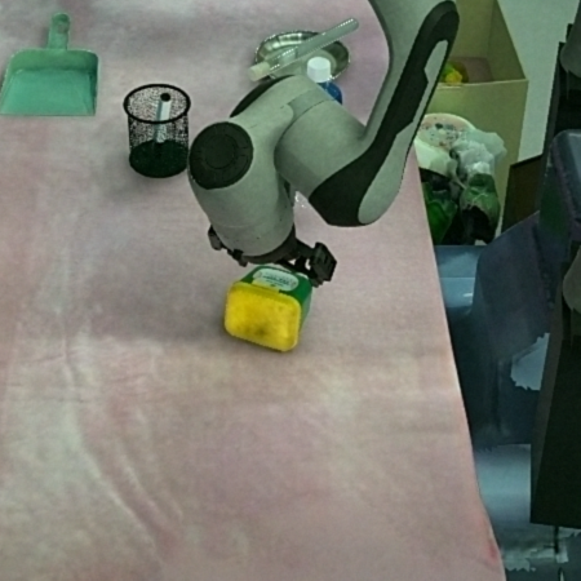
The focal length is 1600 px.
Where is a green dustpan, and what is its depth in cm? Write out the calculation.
Pixel: (50, 78)
Endpoints: (7, 63), (99, 65)
Span in pixels = sqrt((99 - 7)**2 + (65 - 63)**2) = 92 px
True span ~ 13.2 cm
Depth = focal length * true span / span in pixels = 1600 * 13.2 / 92 = 229.6 cm
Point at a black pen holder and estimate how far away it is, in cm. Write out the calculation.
Pixel: (178, 152)
Endpoints: (156, 84), (156, 177)
Span in pixels = 177 - 84 = 93 px
True span ~ 12.6 cm
Depth = focal length * true span / span in pixels = 1600 * 12.6 / 93 = 216.8 cm
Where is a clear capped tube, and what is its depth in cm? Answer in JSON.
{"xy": [349, 23], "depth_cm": 236.6}
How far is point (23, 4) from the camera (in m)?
2.492
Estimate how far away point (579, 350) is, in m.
1.892
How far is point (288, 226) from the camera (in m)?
1.726
